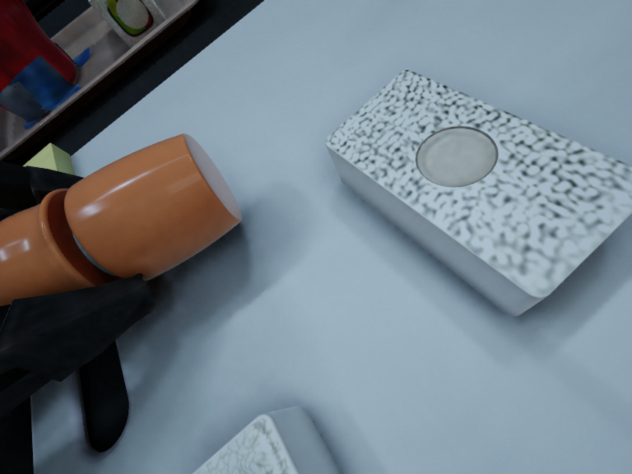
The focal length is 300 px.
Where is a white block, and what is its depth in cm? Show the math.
Position in the image: (456, 184)
Edges: (381, 89), (588, 255)
Apparent size = sqrt((588 - 381)^2 + (255 - 89)^2) = 265 px
Physical size: about 7.0 cm
Distance from the camera = focal length * physical size / apparent size = 300 * 7.0 / 265 = 7.9 cm
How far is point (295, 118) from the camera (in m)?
0.136
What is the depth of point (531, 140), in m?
0.072
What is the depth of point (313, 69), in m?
0.147
